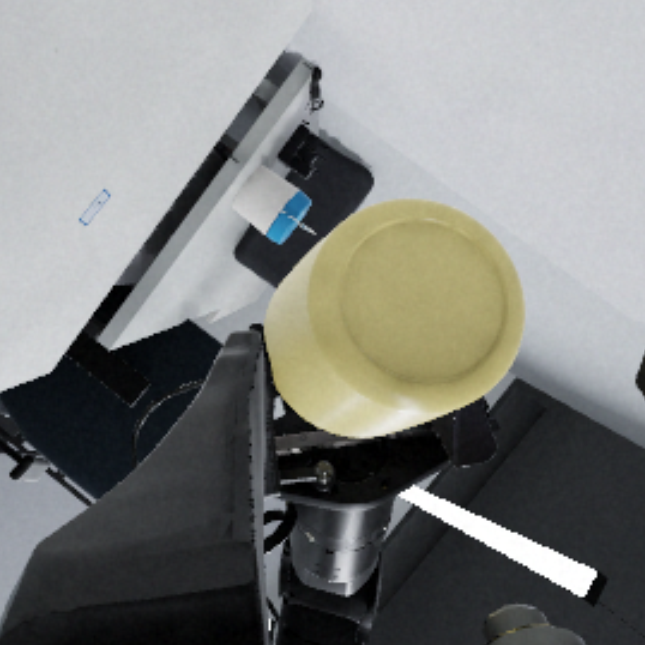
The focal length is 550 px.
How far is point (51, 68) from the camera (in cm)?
34.2
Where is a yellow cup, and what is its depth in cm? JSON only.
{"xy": [430, 344], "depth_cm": 13.5}
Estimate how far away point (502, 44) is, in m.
0.490
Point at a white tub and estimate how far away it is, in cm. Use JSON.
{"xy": [274, 207], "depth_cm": 96.9}
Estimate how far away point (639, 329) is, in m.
0.999
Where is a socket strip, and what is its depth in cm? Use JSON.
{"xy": [300, 166], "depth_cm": 106.9}
